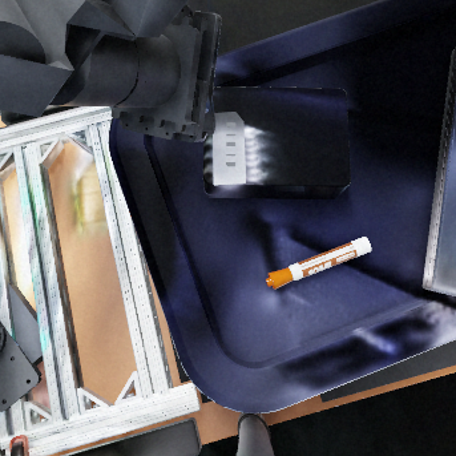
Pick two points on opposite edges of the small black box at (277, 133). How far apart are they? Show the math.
Physical size ~ 12.2 cm
Edges: (277, 88), (277, 199)
Apparent size = 199 - 88 = 111 px
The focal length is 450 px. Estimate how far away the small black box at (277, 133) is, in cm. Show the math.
Depth = focal length * physical size / apparent size = 450 * 12.2 / 111 = 49.5 cm
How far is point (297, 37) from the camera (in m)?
0.542
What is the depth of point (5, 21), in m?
0.194
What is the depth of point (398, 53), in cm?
56.0
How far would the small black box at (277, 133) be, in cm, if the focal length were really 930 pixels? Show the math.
Depth = focal length * physical size / apparent size = 930 * 12.2 / 111 = 102.2 cm
